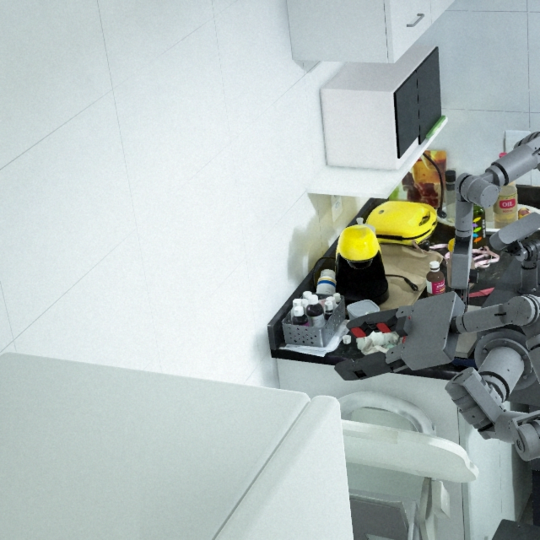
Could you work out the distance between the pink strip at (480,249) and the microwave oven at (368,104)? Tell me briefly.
About 2.1ft, straight-line.
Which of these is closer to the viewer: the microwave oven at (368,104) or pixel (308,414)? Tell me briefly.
Pixel (308,414), I think.
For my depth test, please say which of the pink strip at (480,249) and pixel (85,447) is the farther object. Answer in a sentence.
The pink strip at (480,249) is more distant.
